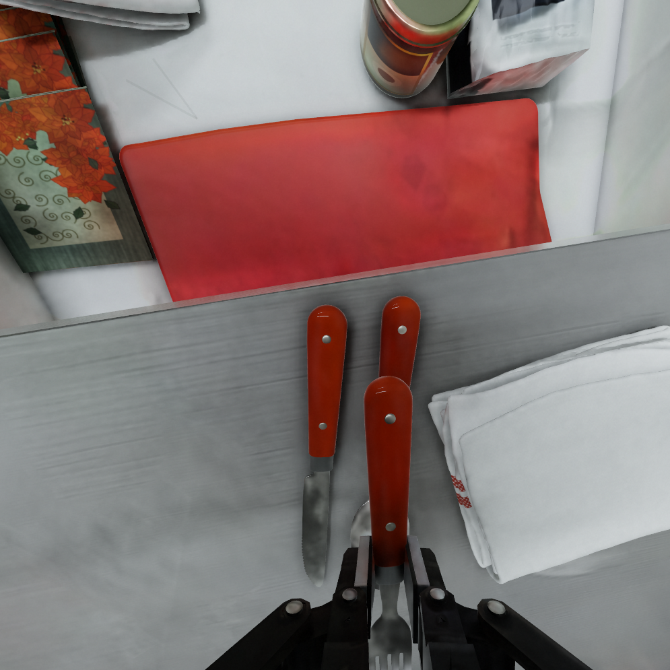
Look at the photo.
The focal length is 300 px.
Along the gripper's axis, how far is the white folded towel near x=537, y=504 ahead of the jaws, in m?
approximately 0.038 meters
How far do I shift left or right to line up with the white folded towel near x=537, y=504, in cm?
9.4 centimeters right
